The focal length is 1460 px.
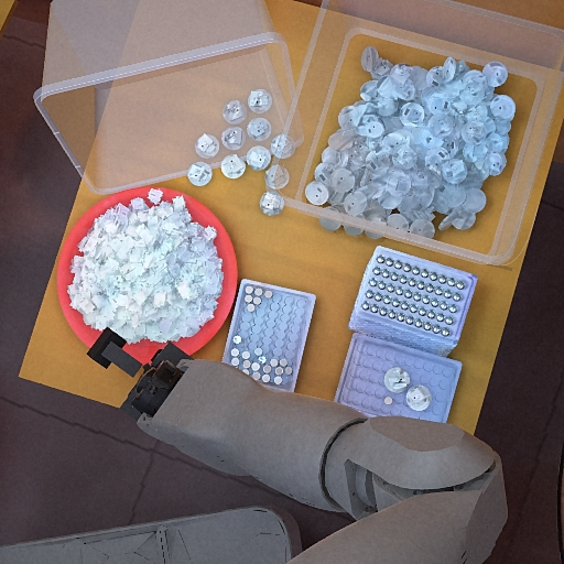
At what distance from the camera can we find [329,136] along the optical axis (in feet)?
6.364

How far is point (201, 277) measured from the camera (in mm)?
1902

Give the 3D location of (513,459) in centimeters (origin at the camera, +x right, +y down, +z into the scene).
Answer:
(37.8, 29.0, 237.6)

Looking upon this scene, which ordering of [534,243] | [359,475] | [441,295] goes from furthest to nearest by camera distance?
[534,243] → [441,295] → [359,475]

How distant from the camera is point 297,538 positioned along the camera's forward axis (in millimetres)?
2275

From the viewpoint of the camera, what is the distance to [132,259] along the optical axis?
1.902 m

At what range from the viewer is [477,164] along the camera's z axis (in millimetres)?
1884

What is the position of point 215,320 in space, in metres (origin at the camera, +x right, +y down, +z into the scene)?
(-0.087, 0.049, 1.896)

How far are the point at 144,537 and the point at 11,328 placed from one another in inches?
20.18

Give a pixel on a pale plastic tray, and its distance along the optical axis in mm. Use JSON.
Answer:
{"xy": [442, 379], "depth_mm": 1863}

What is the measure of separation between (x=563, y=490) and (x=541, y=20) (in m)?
0.580

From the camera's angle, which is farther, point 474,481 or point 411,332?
point 411,332

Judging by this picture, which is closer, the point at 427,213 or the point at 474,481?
the point at 474,481

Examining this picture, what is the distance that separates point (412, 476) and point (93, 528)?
1.232 meters

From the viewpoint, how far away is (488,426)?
2.387 meters

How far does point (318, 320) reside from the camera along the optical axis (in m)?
1.904

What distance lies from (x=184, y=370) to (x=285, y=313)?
0.868ft

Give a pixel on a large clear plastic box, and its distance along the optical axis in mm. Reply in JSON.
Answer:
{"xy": [485, 33], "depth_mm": 1851}

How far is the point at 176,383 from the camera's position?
1.649m
